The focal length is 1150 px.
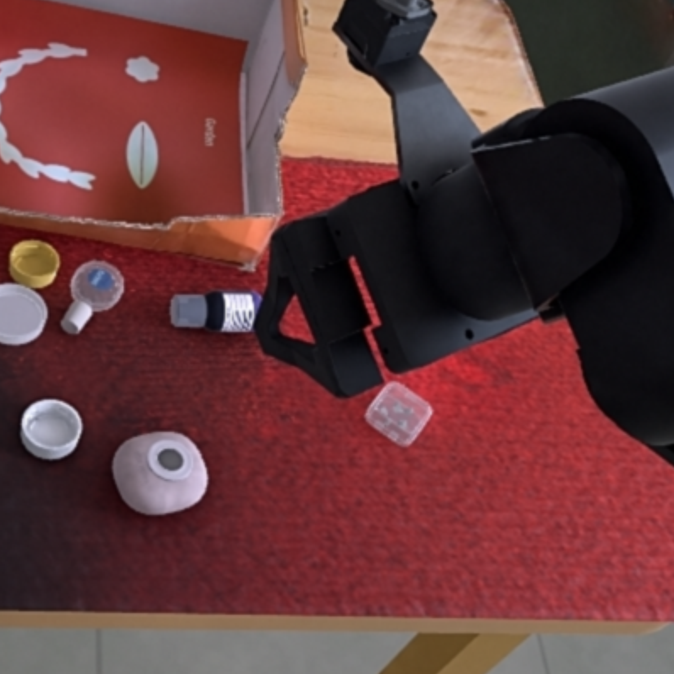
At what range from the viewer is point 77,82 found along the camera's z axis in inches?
34.43

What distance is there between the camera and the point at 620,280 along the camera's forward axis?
0.348 metres

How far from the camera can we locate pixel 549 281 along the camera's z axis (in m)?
0.359

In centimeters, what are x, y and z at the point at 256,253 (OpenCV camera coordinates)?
(-5.6, -5.9, 80.7)

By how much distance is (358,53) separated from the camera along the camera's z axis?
0.429m

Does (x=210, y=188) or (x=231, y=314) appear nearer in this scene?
(x=231, y=314)

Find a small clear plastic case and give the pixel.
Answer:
[414,412]

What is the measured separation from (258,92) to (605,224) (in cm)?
59.1

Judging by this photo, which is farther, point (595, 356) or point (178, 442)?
point (178, 442)

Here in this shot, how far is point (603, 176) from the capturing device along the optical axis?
331 millimetres

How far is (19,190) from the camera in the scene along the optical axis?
2.598 ft

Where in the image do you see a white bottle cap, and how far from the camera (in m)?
(53, 441), 0.685 m

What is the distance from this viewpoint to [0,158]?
804 millimetres

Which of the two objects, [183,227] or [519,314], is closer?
[519,314]

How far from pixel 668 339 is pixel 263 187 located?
0.527 m

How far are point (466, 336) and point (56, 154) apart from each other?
0.488m

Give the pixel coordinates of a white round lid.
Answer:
(24, 319)

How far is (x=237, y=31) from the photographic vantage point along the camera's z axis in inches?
36.06

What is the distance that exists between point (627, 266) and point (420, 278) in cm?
8.8

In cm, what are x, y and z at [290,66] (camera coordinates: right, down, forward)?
(-3.2, -18.7, 80.6)
